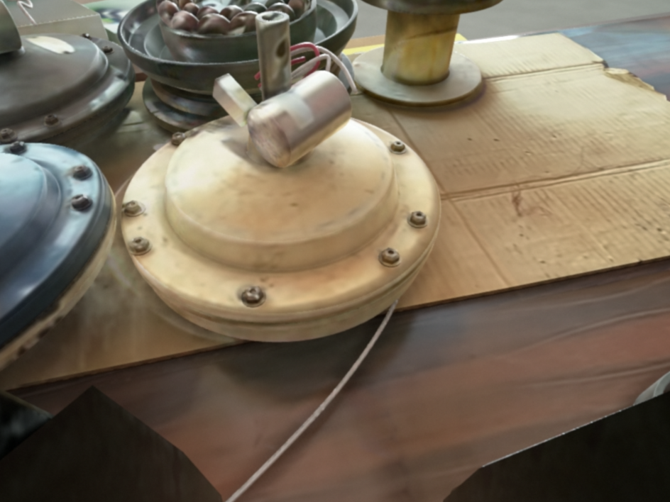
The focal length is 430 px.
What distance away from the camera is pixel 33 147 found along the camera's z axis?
26.6 centimetres

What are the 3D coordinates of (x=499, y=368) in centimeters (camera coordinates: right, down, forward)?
(8.5, 6.1, 23.0)

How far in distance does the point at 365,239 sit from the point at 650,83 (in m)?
0.402

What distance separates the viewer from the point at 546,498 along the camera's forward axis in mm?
41

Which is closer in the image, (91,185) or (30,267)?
(30,267)

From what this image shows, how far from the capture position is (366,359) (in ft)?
0.757

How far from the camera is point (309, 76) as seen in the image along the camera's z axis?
21.7 cm

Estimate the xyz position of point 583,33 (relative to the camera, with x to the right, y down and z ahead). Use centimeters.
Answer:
(28.9, -25.5, 52.7)

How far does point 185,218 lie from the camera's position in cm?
20.9

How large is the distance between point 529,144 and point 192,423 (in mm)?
324

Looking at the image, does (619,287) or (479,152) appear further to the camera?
(479,152)

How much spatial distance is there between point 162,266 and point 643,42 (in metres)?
0.580

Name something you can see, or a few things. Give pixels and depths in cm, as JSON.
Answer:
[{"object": "cream fan motor", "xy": [292, 198], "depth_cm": 20.9}]

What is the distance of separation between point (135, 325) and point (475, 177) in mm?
257

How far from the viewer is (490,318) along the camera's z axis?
0.823ft

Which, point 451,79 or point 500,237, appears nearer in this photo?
point 500,237

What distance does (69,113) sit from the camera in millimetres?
301

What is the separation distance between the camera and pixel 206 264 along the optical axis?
20.7cm
